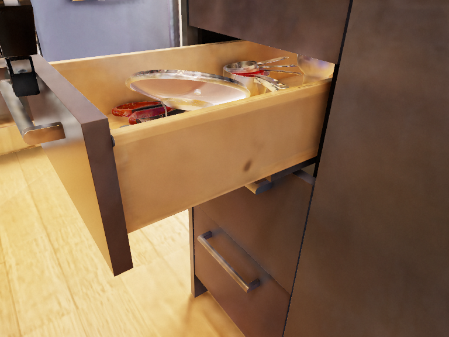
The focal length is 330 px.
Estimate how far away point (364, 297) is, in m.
0.42
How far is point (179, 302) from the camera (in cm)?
93.7
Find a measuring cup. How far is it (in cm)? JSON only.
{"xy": [243, 64], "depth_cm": 61.7}
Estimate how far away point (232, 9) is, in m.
0.47
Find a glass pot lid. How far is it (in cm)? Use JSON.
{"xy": [171, 86], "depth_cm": 40.4}
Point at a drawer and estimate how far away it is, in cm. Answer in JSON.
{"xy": [255, 293], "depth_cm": 65.5}
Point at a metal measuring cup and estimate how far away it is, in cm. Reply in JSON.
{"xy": [273, 82], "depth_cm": 52.0}
